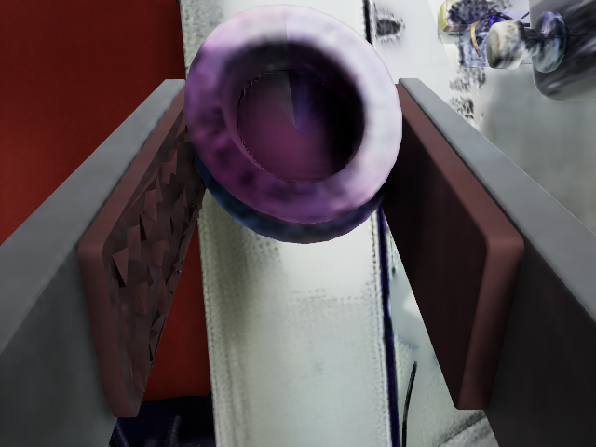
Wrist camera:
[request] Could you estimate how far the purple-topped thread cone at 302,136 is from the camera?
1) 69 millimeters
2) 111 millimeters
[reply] 1
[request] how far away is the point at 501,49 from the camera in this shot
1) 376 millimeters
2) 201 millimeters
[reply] 2
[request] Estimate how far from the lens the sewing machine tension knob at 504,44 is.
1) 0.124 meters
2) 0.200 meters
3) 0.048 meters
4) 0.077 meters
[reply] 2
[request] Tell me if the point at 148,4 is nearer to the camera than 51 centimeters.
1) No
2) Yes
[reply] 1
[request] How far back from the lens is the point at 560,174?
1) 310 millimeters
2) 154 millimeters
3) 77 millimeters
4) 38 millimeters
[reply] 1
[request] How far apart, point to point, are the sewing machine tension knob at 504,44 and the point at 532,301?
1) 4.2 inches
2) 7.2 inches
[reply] 2
